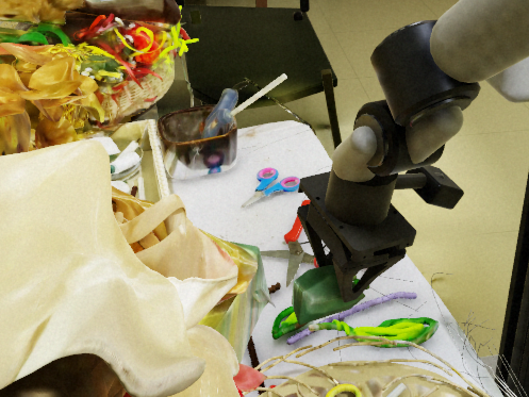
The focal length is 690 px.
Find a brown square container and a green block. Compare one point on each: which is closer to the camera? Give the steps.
Brown square container: at (202, 154), depth ≈ 107.7 cm
Green block: at (319, 299), depth ≈ 64.1 cm
Depths: 64.1 < 107.7
Closer to the camera: green block
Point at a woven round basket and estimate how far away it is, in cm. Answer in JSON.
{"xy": [433, 383], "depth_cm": 66.4}
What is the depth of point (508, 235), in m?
2.040
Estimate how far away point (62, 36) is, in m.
1.117
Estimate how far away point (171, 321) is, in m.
0.463
